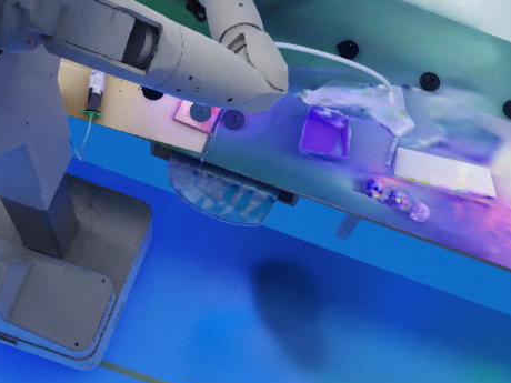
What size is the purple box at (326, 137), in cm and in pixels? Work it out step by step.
Actual size ~ 11.3 cm
Endpoints: (323, 155), (332, 110)
Size in the image = sqrt((332 - 323)**2 + (155 - 110)**2) = 46 px
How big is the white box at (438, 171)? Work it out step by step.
Actual size ~ 25.8 cm
Endpoints: (393, 161), (493, 185)
Size in the image = sqrt((493 - 393)**2 + (185 - 161)**2) = 103 px
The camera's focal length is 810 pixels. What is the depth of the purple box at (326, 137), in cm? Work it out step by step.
Depth = focal length * actual size / size in the image = 810 * 11.3 / 46 = 199.0 cm
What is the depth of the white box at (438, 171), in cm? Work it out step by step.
Depth = focal length * actual size / size in the image = 810 * 25.8 / 103 = 202.9 cm
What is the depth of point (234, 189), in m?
2.00
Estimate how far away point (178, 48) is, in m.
1.26
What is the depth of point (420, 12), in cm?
220.0
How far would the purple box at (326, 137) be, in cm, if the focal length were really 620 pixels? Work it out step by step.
Depth = focal length * actual size / size in the image = 620 * 11.3 / 46 = 152.3 cm
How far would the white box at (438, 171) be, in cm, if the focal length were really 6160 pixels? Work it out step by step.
Depth = focal length * actual size / size in the image = 6160 * 25.8 / 103 = 1543.0 cm
